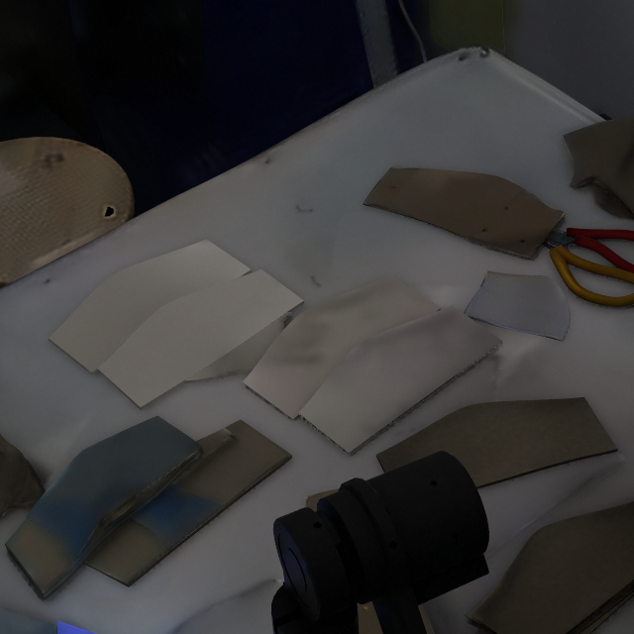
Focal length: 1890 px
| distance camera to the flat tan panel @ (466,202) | 1.91 m |
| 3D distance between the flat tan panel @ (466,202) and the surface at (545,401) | 0.29 m |
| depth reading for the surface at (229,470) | 1.66 m |
